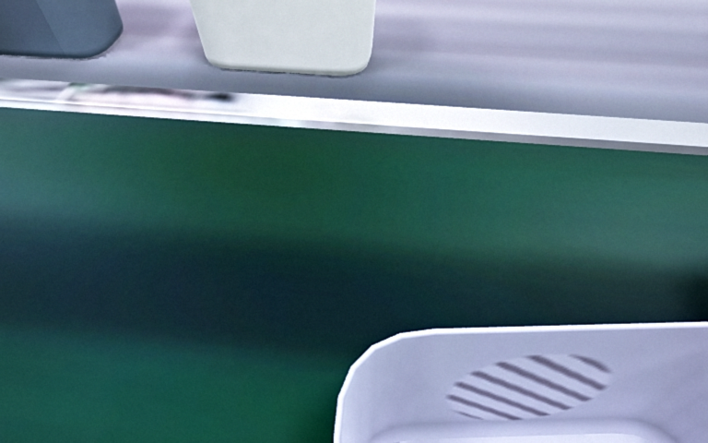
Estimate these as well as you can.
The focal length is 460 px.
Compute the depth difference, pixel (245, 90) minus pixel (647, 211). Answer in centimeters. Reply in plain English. Measured from the camera, pixel (245, 90) sits behind pixel (647, 211) by 11.4 centimetres.
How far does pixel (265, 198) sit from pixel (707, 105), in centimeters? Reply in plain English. distance from pixel (707, 105) to pixel (265, 198) is roughly 48.3 centimetres
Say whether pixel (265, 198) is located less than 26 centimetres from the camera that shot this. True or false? false
